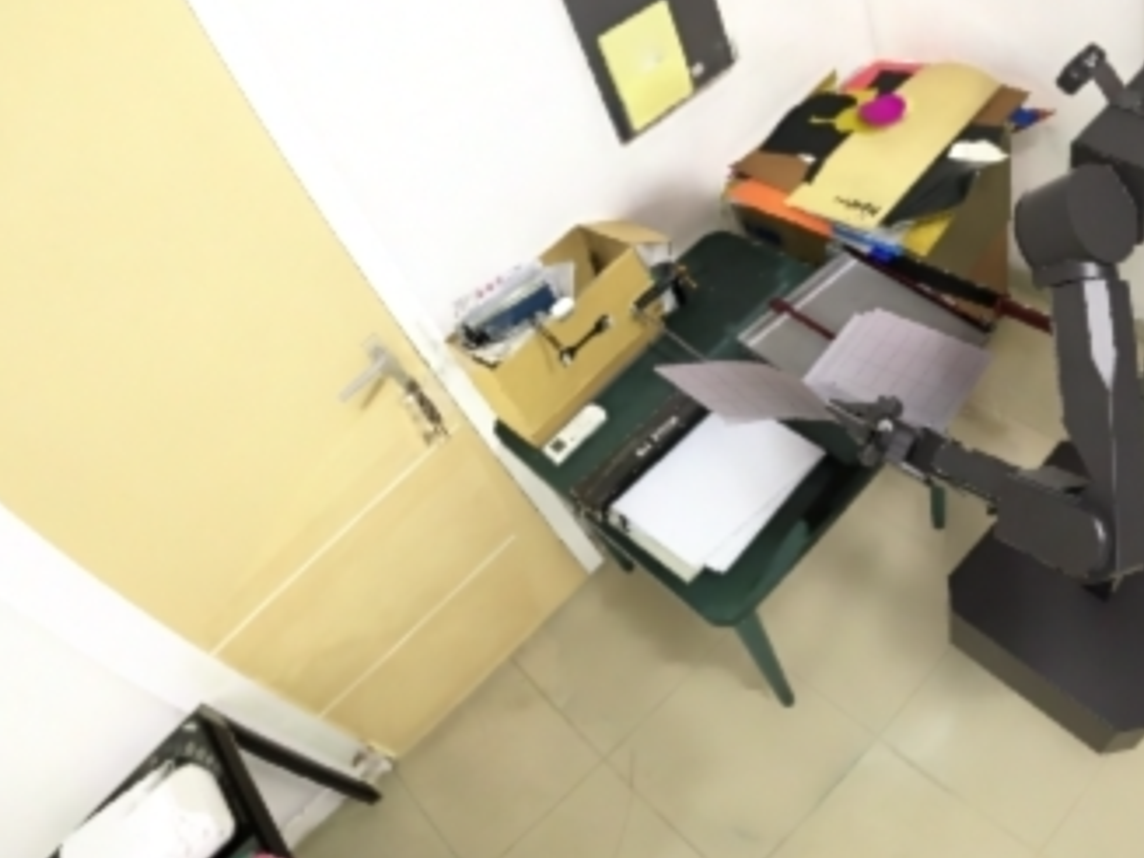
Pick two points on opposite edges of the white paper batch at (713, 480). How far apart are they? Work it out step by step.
Physical span ~ 31.1 cm
Opposite edges: (651, 537), (774, 427)
Apparent span = sqrt((774 - 651)**2 + (537 - 427)**2) = 165 px
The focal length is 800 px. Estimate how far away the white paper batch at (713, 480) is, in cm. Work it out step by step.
Distance = focal length * physical span / apparent span = 800 * 31.1 / 165 = 150.8 cm
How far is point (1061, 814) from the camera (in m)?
1.491
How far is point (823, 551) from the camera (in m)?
2.151
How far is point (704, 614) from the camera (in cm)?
134.6
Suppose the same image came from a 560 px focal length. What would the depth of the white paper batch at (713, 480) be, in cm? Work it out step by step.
Distance = focal length * physical span / apparent span = 560 * 31.1 / 165 = 105.6 cm
